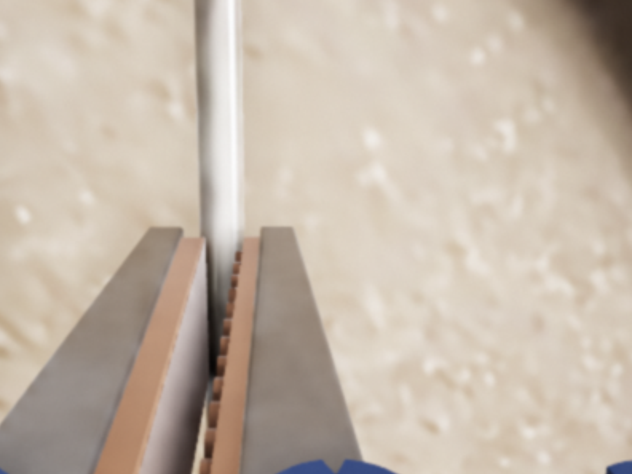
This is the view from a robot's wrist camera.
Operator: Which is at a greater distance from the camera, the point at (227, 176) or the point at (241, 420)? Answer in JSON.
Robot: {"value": "point at (227, 176)"}
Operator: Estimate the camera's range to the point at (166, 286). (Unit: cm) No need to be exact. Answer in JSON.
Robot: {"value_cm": 8}
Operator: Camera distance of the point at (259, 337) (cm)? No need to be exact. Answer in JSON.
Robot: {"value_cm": 7}
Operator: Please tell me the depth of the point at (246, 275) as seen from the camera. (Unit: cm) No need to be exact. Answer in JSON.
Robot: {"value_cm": 9}
